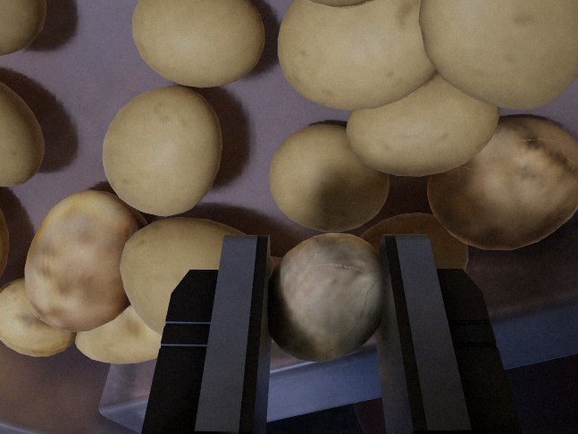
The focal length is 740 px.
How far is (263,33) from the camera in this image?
0.171m

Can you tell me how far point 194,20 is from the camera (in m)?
0.159

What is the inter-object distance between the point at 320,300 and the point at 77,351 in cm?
18.0

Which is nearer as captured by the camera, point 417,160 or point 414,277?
point 414,277

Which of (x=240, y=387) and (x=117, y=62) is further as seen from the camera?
(x=117, y=62)

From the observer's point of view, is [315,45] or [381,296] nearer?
[381,296]

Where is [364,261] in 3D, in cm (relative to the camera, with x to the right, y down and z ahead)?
(1.1, 0.6, 10.8)

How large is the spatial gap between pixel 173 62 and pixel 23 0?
36 millimetres

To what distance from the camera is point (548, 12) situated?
14.7cm

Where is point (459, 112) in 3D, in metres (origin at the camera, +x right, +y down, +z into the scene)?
(0.040, -0.025, 0.175)

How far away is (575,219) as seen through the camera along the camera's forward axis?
22.8 centimetres

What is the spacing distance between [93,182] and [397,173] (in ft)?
0.307

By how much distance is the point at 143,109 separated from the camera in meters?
0.176

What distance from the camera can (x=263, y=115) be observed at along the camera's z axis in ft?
0.675

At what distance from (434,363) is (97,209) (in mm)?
134

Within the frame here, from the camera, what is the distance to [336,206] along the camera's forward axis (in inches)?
7.40

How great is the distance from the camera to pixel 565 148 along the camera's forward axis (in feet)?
0.605
